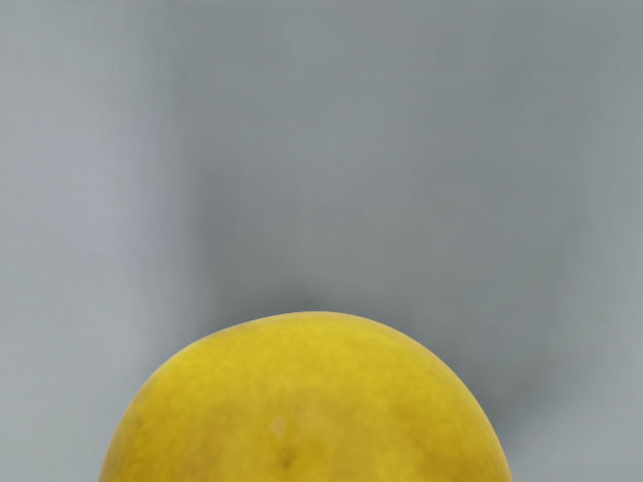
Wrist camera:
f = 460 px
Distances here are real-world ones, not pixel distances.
(1) What distance is there between the spot at (73, 86) and the spot at (193, 287)?
Solution: 60 millimeters
(2) Please estimate how far the spot at (341, 309) lies from the spot at (124, 50).
Solution: 89 millimeters
(3) how far away is the spot at (341, 309) from the camera in this shot
Solution: 136 millimeters
(4) how far is the spot at (156, 165) from the spot at (453, 162) in real life
Solution: 78 millimeters
(5) distance camera the spot at (193, 287)
Solution: 134 millimeters
